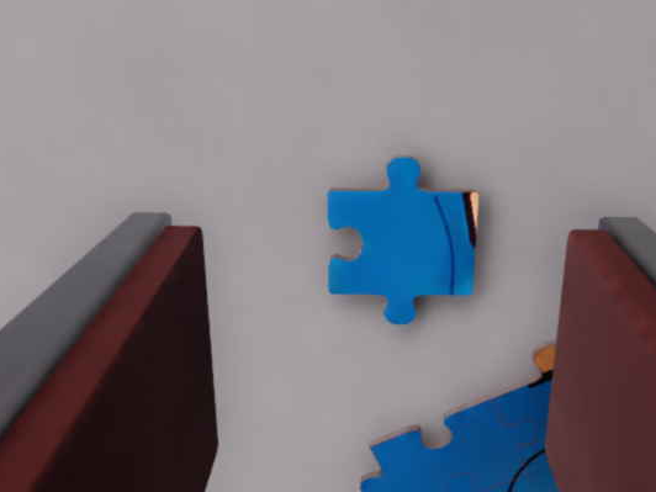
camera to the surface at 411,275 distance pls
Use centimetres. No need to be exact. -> Around 11 centimetres
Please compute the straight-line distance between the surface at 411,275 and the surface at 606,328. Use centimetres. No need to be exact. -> Around 5 centimetres
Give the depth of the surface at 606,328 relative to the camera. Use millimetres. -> Around 59 millimetres
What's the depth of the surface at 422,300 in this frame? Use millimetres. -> Around 116 millimetres
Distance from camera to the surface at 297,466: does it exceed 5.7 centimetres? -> Yep
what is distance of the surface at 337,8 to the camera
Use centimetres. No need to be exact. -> Around 10 centimetres
